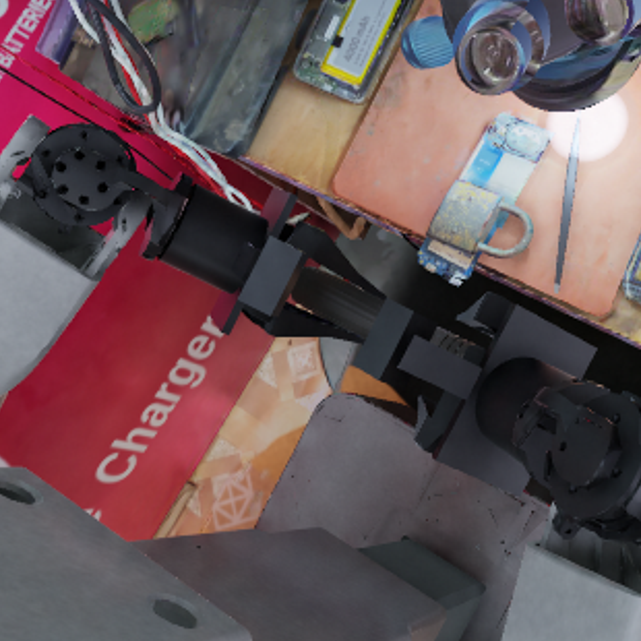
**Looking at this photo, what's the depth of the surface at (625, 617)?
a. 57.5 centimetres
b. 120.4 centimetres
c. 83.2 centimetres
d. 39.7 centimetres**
d. 39.7 centimetres

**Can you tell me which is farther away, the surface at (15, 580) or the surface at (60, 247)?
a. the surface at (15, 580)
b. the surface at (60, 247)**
b. the surface at (60, 247)

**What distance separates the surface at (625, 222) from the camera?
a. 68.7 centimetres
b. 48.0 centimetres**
a. 68.7 centimetres

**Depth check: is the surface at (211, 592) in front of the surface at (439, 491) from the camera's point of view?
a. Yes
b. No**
a. Yes

